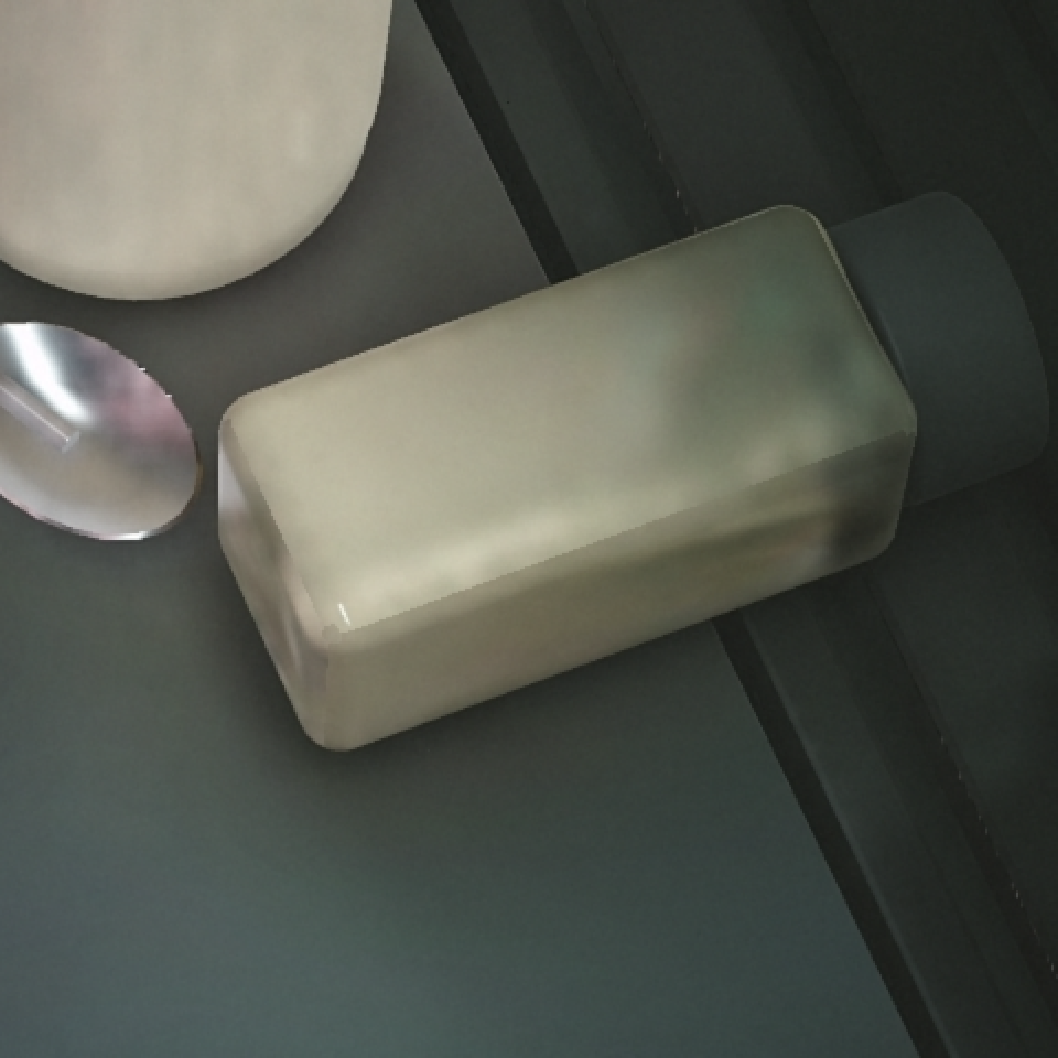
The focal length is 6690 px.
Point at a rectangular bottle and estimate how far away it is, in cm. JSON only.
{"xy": [679, 448], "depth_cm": 89.4}
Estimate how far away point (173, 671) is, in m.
0.924
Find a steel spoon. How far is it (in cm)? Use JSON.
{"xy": [93, 417], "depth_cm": 94.0}
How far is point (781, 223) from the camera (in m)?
0.909
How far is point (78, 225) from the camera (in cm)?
92.6
